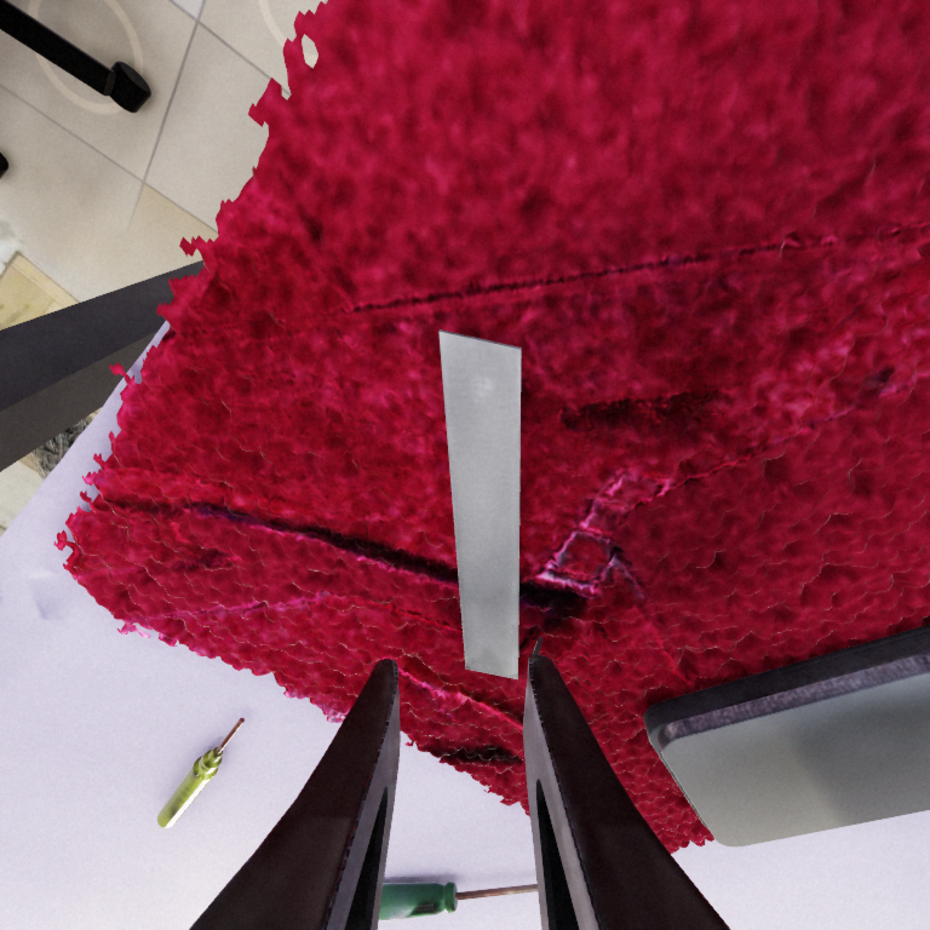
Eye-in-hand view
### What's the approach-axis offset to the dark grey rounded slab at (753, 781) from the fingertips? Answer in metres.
0.021 metres or so.

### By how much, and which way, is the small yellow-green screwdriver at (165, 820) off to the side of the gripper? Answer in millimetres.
Probably 118 millimetres to the left.

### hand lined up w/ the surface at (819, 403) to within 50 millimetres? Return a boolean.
false

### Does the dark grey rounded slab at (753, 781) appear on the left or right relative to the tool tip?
Pretty sure it's right.

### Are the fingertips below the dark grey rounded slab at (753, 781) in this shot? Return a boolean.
False.

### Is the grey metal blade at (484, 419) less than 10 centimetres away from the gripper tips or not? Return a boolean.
true

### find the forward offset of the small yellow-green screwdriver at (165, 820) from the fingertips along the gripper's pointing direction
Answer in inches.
1.3 inches more.

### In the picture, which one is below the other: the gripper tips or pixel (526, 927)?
In the picture, pixel (526, 927) is below the gripper tips.

